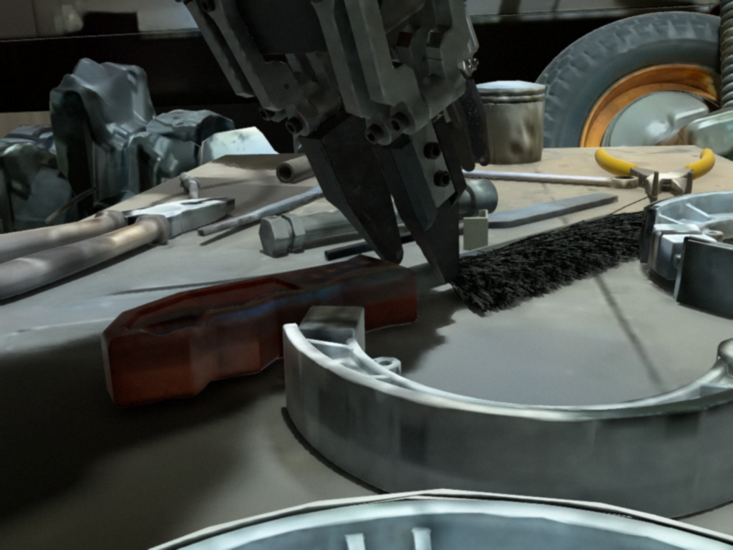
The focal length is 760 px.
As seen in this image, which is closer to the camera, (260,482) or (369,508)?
(369,508)

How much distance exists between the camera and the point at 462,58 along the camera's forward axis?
523 millimetres

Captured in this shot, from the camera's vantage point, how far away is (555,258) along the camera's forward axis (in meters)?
0.301

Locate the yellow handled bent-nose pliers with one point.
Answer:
[676, 179]

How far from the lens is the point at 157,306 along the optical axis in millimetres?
219

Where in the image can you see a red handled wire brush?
(209,341)

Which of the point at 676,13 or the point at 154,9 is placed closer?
the point at 676,13

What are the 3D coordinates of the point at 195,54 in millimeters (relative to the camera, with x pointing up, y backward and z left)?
(336, -1149, 259)

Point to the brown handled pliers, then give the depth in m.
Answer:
(109, 235), 0.341 m

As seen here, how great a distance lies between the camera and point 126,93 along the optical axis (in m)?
1.091

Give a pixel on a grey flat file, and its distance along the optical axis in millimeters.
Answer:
(595, 200), 420 millimeters

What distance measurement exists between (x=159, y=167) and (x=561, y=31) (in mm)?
594

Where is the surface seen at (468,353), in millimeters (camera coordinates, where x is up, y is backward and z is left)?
(-24, -230, -31)

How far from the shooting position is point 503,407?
14.5 centimetres

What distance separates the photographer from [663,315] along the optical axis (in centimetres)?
25.6

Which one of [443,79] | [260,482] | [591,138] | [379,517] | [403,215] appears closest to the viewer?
[379,517]

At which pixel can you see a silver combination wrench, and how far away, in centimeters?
(629,181), 46.6 centimeters

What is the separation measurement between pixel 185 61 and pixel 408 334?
3.322ft

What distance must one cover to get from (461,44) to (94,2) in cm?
107.5

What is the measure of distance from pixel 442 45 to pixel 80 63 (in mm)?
951

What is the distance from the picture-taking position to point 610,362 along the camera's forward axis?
0.220m

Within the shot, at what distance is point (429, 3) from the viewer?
0.214 meters
